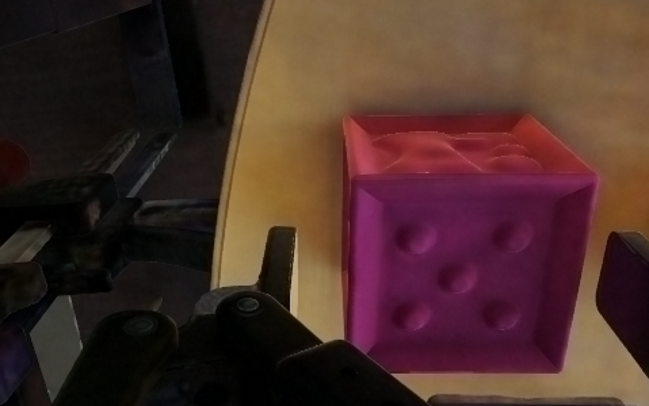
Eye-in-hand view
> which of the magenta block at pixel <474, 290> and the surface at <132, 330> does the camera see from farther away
the magenta block at pixel <474, 290>
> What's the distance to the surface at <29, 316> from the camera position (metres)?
about 0.260 m
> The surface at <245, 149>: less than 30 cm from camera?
yep
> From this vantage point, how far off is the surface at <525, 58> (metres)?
about 0.190 m
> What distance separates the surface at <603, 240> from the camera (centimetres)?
about 21.2 cm
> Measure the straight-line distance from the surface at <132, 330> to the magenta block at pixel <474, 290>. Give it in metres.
about 0.087 m
